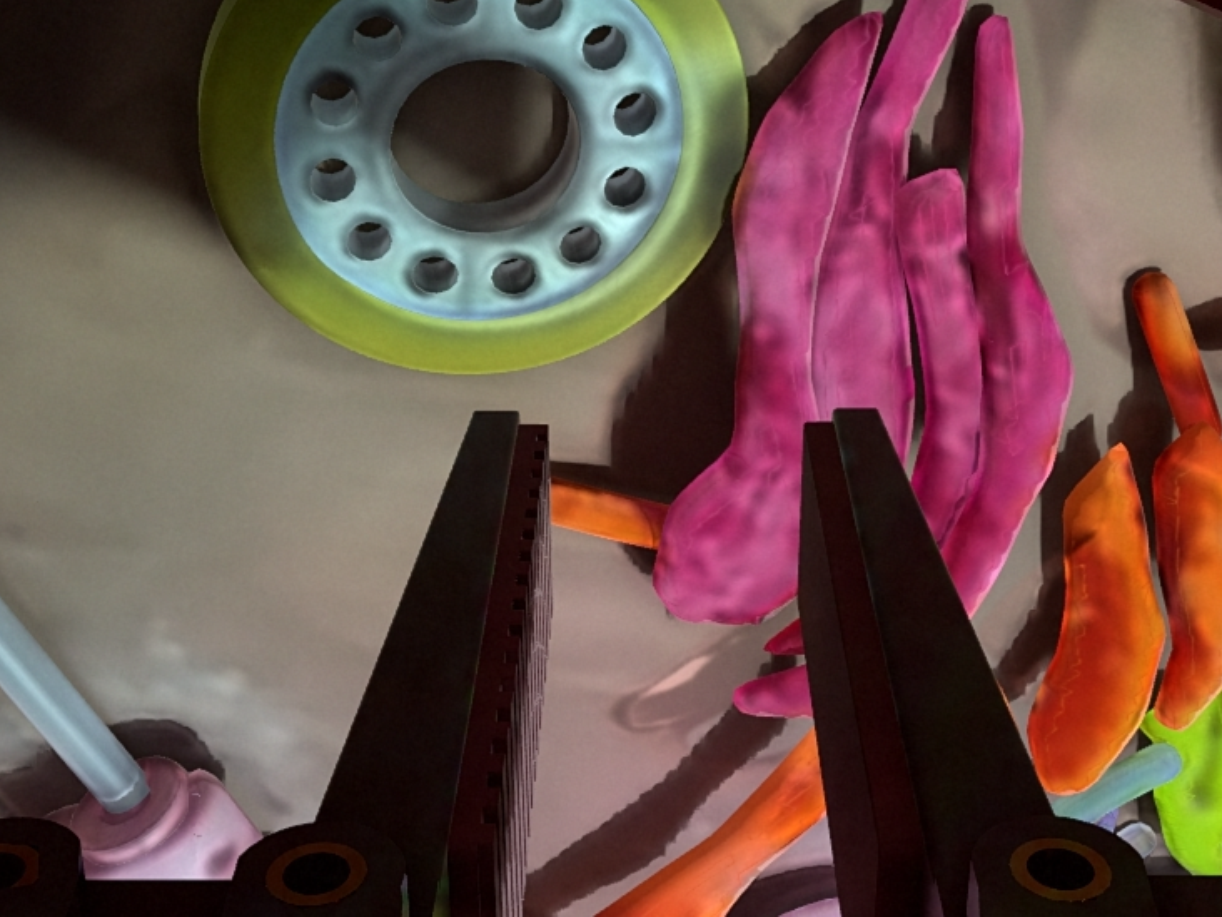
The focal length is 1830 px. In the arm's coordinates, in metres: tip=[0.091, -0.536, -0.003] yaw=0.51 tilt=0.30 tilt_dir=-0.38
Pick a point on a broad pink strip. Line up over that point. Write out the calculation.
Broad pink strip: pixel (700, 568)
Spot straight below the gripper: (575, 200)
Gap right in the image ≈ 0.013 m
Gap up in the image ≈ -0.052 m
Image right, in the arm's axes = (cos(yaw), sin(yaw)) = (cos(0.51), sin(0.51)) = (0.873, 0.488)
Image up, in the arm's axes = (-sin(yaw), cos(yaw)) = (-0.488, 0.873)
Move = gap right × image right + gap up × image up = 0.013 × (0.873, 0.488) + (-0.052) × (-0.488, 0.873) = (0.037, -0.039) m
New position = tip + move = (0.091, -0.536) + (0.037, -0.039) = (0.128, -0.575) m
Distance to move = √(0.037² + (-0.039)²) = 0.054 m
Lined up already (within 0.02 m)? 0.054 ≥ 0.02, so no
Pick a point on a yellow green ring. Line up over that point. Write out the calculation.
Yellow green ring: pixel (374, 281)
Spot straight below the gripper: (575, 200)
Gap right in the image ≈ -0.027 m
Gap up in the image ≈ -0.005 m
Image right, in the arm's axes = (cos(yaw), sin(yaw)) = (cos(0.51), sin(0.51)) = (0.873, 0.488)
Image up, in the arm's axes = (-sin(yaw), cos(yaw)) = (-0.488, 0.873)
Move = gap right × image right + gap up × image up = -0.027 × (0.873, 0.488) + (-0.005) × (-0.488, 0.873) = (-0.021, -0.018) m
New position = tip + move = (0.091, -0.536) + (-0.021, -0.018) = (0.070, -0.554) m
Distance to move = √((-0.021)² + (-0.018)²) = 0.028 m
Lined up already (within 0.02 m)? 0.028 ≥ 0.02, so no
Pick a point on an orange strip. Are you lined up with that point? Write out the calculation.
Orange strip: pixel (1202, 488)
Spot straight below the gripper: (575, 200)
Gap right in the image ≈ 0.090 m
Gap up in the image ≈ -0.050 m
Image right, in the arm's axes = (cos(yaw), sin(yaw)) = (cos(0.51), sin(0.51)) = (0.873, 0.488)
Image up, in the arm's axes = (-sin(yaw), cos(yaw)) = (-0.488, 0.873)
Move = gap right × image right + gap up × image up = 0.090 × (0.873, 0.488) + (-0.050) × (-0.488, 0.873) = (0.103, 0.000) m
New position = tip + move = (0.091, -0.536) + (0.103, 0.000) = (0.194, -0.536) m
Distance to move = √(0.103² + 0.000²) = 0.103 m
Lined up (within 0.02 m)? 0.103 ≥ 0.02, so no
